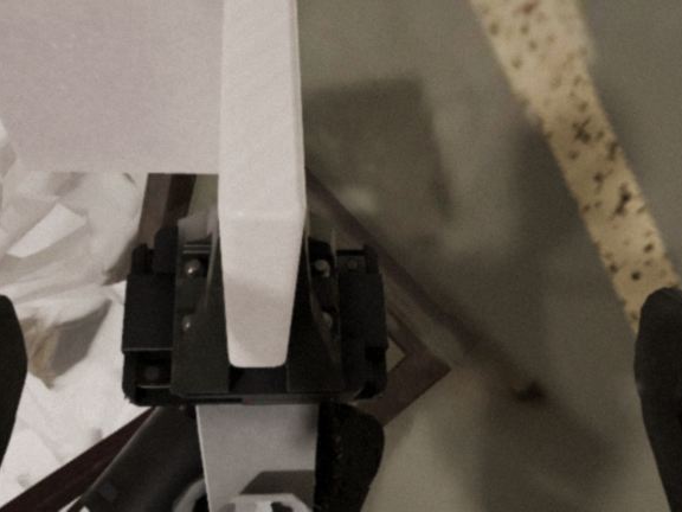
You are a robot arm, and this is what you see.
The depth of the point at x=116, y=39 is 7 inches.
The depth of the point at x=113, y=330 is 32 inches.
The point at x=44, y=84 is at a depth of 8 inches.
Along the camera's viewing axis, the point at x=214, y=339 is 9 inches out.
